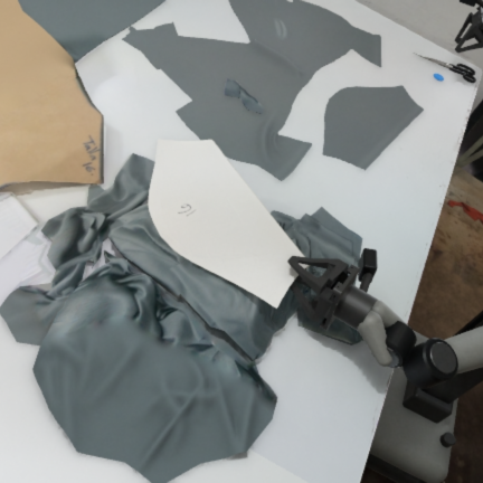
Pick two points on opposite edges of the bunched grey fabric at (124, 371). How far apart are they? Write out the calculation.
True size ≈ 31.1 cm
Edges: (55, 317), (232, 455)
Size in the image = √((232 − 55)² + (455 − 317)²) = 224 px
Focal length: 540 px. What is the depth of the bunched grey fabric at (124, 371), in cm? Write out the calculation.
Distance from the camera = focal length × true size / size in the image = 540 × 31.1 / 224 = 75.0 cm
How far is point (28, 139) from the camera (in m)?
0.903
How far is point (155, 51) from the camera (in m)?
1.214
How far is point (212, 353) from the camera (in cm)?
79.0
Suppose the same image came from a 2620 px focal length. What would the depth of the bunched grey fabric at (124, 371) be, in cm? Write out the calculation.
Distance from the camera = focal length × true size / size in the image = 2620 × 31.1 / 224 = 363.8 cm
